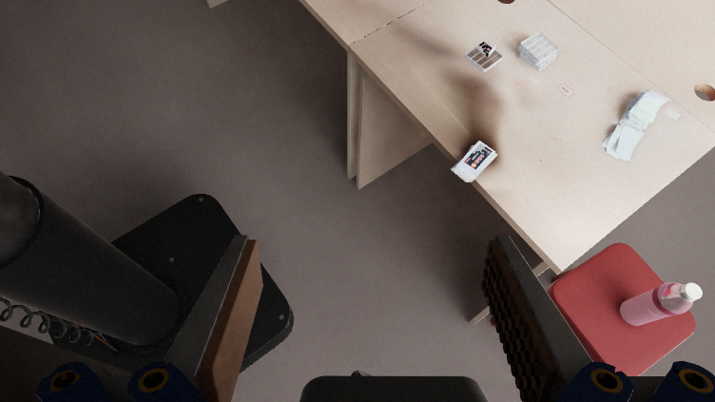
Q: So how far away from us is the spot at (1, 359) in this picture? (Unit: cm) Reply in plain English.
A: Seen from the camera, the spot at (1, 359) lies at a depth of 12.9 cm.
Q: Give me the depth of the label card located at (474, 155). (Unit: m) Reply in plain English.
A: The label card located at (474, 155) is at a depth of 0.961 m.
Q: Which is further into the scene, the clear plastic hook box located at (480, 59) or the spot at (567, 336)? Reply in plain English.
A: Looking at the clear plastic hook box located at (480, 59) and the spot at (567, 336), the one further back is the clear plastic hook box located at (480, 59).
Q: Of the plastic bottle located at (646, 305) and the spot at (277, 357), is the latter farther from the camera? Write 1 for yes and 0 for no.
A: 1
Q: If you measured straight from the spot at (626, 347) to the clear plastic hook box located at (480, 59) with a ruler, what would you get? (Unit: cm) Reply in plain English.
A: The direct distance between the spot at (626, 347) and the clear plastic hook box located at (480, 59) works out to 78.0 cm.
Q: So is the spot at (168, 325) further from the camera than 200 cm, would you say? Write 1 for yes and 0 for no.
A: 0
